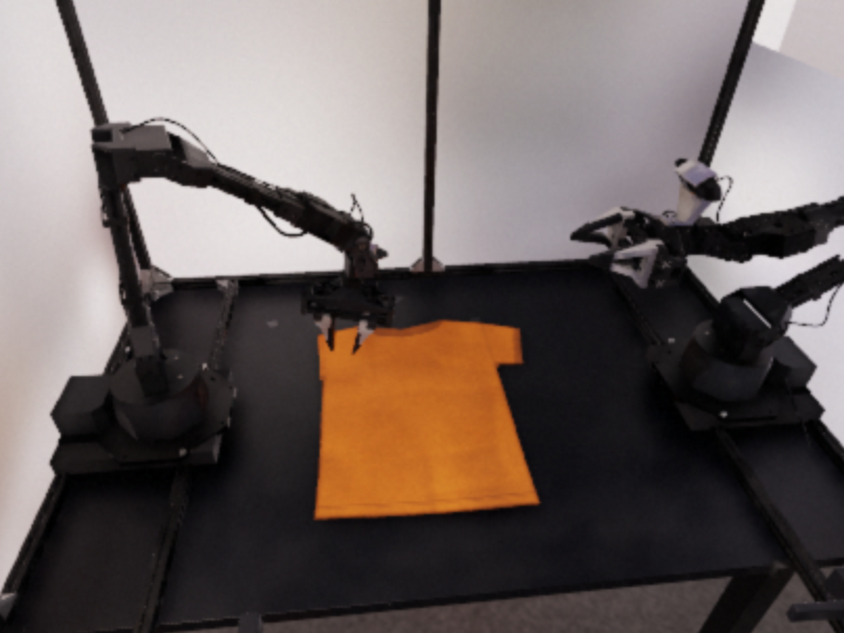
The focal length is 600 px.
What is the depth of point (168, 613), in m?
0.73
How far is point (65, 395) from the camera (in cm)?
89.9
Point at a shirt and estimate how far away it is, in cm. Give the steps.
Pixel: (418, 406)
Endpoints: (321, 425), (509, 411)
Apparent span = √((509 − 321)² + (425 − 411)²) = 189 px
True span ≈ 31.3 cm
Depth = focal length × true span / apparent span = 600 × 31.3 / 189 = 99.4 cm
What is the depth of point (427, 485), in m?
0.88
